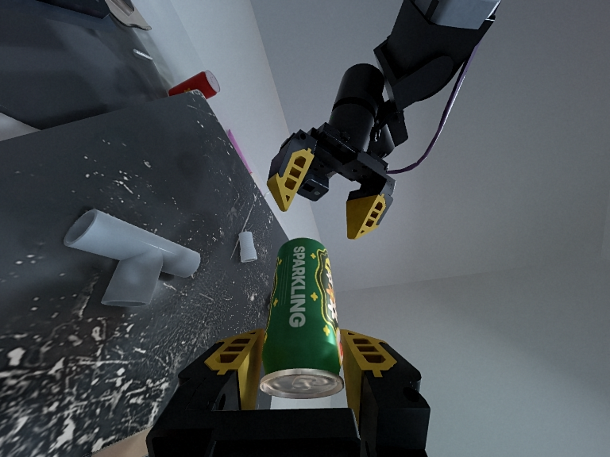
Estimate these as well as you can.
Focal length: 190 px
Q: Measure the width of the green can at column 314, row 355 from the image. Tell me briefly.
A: I'd say 5.2 centimeters.
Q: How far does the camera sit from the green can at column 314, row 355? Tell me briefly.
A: 11.1 centimeters from the camera.
